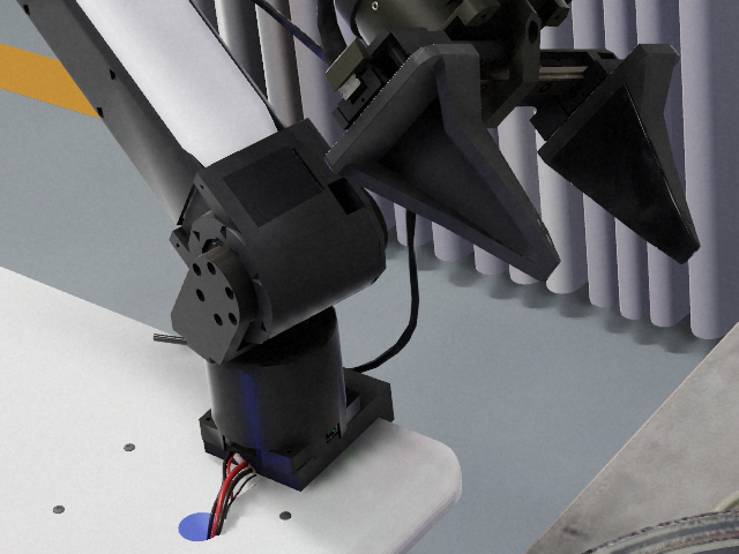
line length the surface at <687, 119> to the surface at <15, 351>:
1.14 metres.
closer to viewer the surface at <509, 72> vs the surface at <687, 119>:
The surface at <509, 72>.
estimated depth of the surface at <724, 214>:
2.43 metres.
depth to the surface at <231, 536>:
1.22 metres.
